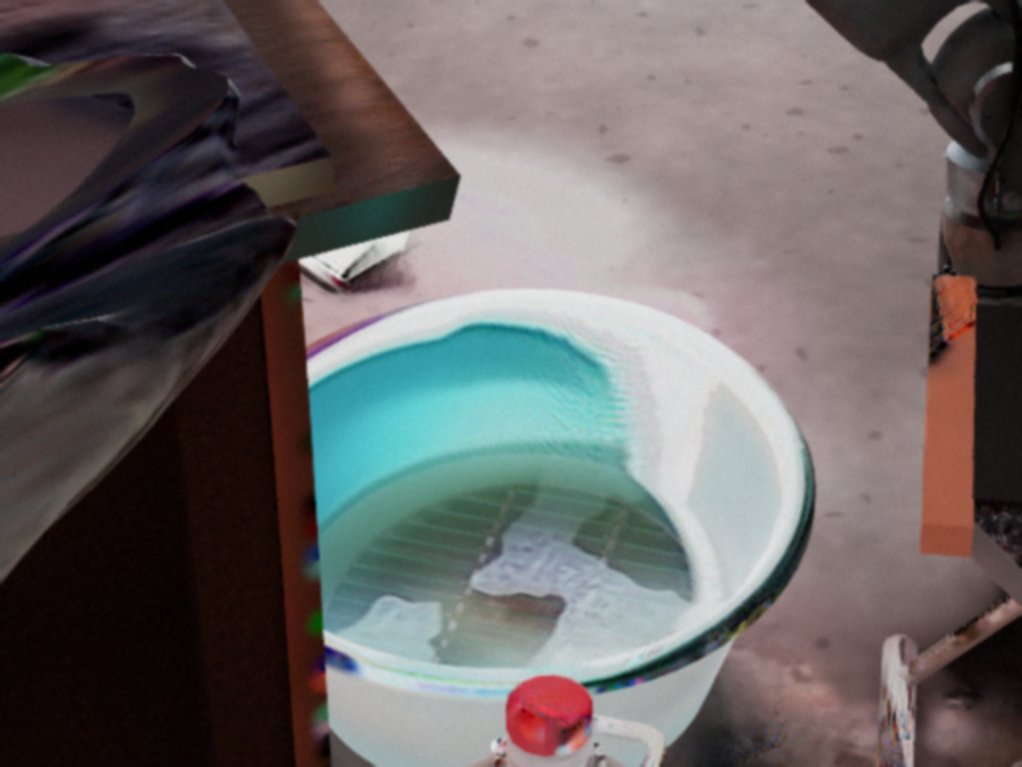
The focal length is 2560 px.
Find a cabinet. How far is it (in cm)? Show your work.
Pixel: (291, 337)
Edges: (276, 516), (315, 513)
Apparent size = sqrt((315 - 276)^2 + (516 - 513)^2) = 39 px
Real size ≈ 1.8 cm
Depth = focal length * real size / apparent size = 2560 * 1.8 / 39 = 118.2 cm
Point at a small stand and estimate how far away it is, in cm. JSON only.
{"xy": [990, 387], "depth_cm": 151.2}
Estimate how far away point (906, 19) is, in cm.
162.4
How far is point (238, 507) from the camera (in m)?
1.143
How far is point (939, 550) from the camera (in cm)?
142.5
